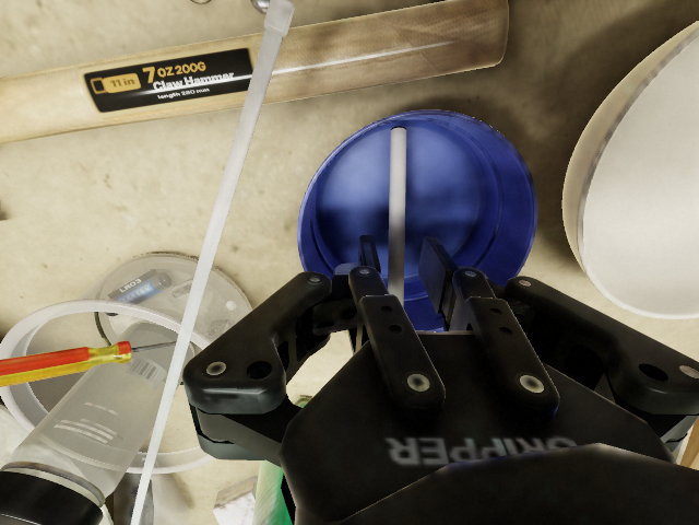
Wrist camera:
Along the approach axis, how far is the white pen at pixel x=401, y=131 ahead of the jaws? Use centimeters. 2 centimeters.
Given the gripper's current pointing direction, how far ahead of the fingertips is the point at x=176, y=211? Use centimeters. 3 centimeters.
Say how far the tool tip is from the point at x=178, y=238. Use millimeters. 128 millimeters.
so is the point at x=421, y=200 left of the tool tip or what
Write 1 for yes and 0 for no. 0
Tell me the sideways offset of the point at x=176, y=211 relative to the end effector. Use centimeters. Left: 12 centimeters.
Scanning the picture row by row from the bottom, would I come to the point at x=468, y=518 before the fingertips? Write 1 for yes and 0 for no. 1.
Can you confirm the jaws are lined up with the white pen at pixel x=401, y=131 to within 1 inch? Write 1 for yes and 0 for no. 0
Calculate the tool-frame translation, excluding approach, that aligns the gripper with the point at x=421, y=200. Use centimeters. Right: 2 centimeters, up: 2 centimeters.
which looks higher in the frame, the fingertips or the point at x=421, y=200 The point at x=421, y=200.
